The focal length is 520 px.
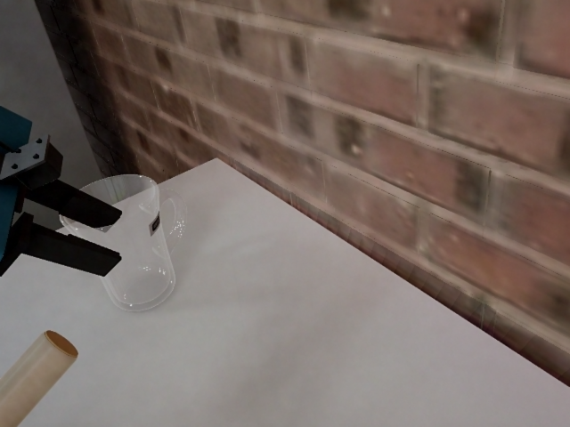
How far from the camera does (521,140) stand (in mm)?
314

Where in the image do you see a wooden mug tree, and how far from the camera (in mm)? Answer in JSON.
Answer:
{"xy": [19, 401], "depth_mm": 103}

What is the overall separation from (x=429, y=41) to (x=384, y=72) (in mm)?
50

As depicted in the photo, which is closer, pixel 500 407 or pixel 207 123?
pixel 500 407

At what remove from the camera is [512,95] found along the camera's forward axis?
305mm

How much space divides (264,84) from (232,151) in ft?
0.49

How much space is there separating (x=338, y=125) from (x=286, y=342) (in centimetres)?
18.9

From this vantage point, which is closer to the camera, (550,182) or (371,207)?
(550,182)

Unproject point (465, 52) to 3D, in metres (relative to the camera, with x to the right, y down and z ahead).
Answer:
(0.110, -0.098, 0.317)

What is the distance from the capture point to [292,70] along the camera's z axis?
0.47 meters

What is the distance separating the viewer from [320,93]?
1.480 feet

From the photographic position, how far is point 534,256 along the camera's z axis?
1.142ft

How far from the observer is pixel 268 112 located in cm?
53.5

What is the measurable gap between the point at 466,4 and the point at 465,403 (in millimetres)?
257

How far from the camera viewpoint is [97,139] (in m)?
1.19

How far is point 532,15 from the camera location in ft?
0.90

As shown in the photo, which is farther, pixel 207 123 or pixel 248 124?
pixel 207 123

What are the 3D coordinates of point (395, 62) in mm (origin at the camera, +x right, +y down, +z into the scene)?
(78, -106, 366)
